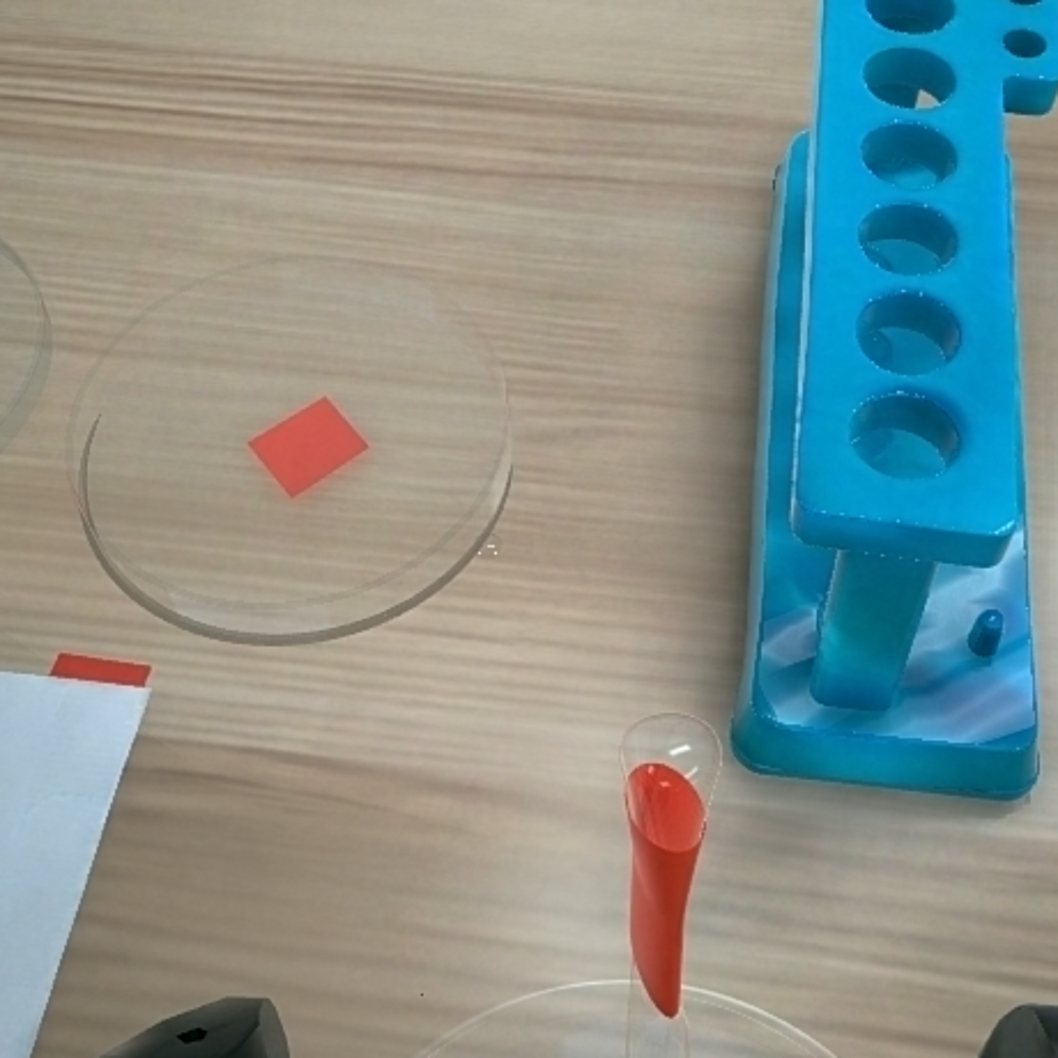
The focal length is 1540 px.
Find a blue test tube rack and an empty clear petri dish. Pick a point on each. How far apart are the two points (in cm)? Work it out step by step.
Blue test tube rack: at (893, 401), depth ≈ 26.0 cm
Empty clear petri dish: at (235, 491), depth ≈ 33.4 cm
Difference across the image ≈ 12.9 cm
Depth difference = 33.4 - 26.0 = 7.4 cm
Distance = √(difference across the image² + depth difference²) = √(12.9² + 7.4²) = 14.9 cm
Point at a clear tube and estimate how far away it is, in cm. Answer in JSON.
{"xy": [681, 783], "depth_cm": 14.9}
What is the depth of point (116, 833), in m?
0.291
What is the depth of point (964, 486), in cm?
24.8
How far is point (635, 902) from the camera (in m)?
0.164
